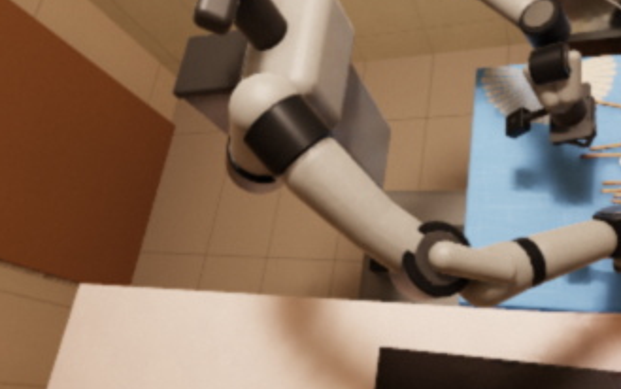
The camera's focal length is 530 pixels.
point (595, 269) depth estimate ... 904 millimetres
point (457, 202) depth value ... 1661 millimetres
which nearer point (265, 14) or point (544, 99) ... point (265, 14)
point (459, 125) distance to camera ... 1991 millimetres
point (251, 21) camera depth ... 688 millimetres
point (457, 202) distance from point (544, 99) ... 877 millimetres
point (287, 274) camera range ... 2066 millimetres
